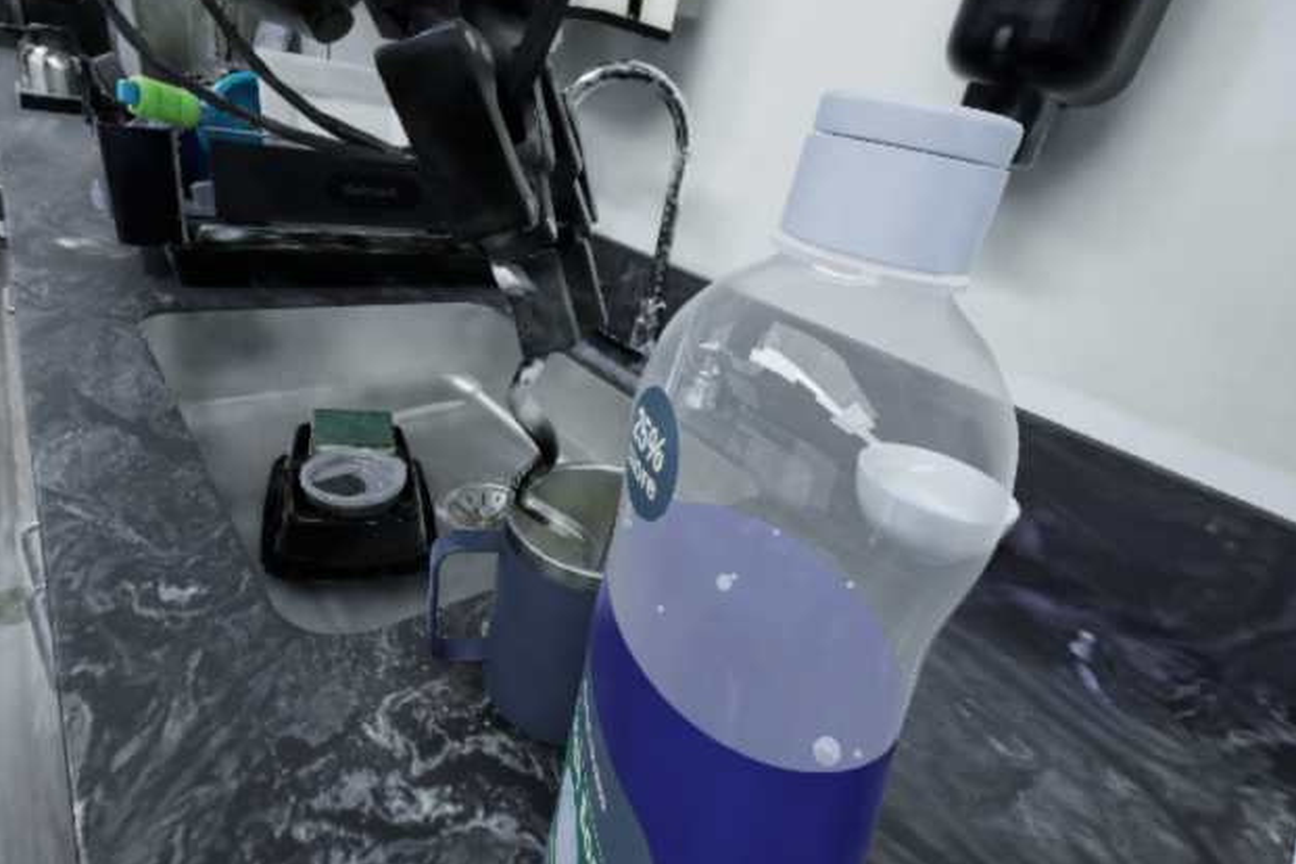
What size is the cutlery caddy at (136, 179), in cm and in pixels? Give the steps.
Real size ≈ 11.6 cm
Edge pixels: (130, 125), (144, 246)
Size in the image = √((144 − 130)² + (246 − 125)²) = 122 px
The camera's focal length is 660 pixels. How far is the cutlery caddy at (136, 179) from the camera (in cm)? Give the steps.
Distance = focal length × real size / size in the image = 660 × 11.6 / 122 = 62.8 cm
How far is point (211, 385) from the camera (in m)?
0.742
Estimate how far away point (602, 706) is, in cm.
13.5
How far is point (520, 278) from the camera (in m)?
0.228
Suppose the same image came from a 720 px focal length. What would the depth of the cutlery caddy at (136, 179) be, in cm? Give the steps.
Distance = focal length × real size / size in the image = 720 × 11.6 / 122 = 68.5 cm
